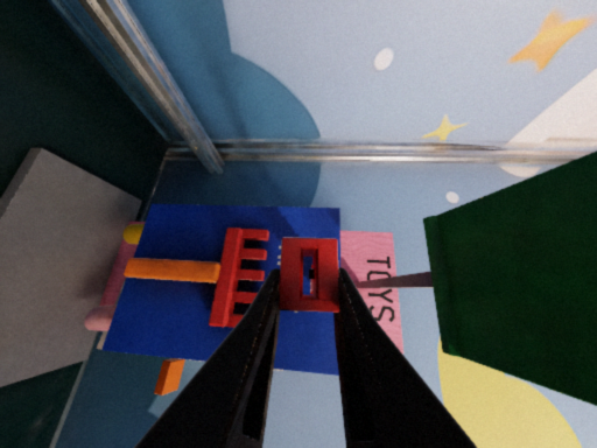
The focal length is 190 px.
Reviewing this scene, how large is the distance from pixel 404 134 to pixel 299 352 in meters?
0.429

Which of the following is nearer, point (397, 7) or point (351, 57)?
point (397, 7)

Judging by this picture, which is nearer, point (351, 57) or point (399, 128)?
point (351, 57)

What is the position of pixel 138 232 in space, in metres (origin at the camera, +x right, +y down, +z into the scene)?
(-0.205, 0.011, 0.248)

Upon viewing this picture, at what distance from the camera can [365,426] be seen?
2.92 inches

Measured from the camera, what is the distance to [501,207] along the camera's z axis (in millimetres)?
73

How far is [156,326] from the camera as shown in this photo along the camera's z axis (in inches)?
6.24

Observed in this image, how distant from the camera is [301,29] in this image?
25.3 centimetres

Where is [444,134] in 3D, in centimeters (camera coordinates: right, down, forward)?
(28.9, -17.6, 38.3)

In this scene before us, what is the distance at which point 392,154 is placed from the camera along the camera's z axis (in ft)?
1.310

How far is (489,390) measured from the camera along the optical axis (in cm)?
27.7

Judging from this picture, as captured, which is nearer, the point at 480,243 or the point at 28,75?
the point at 480,243

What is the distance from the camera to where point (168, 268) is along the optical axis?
0.516 ft

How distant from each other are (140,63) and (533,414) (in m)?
0.703

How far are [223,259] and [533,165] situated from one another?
2.035 feet

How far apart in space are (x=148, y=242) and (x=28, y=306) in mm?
152

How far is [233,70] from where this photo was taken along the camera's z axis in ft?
0.979
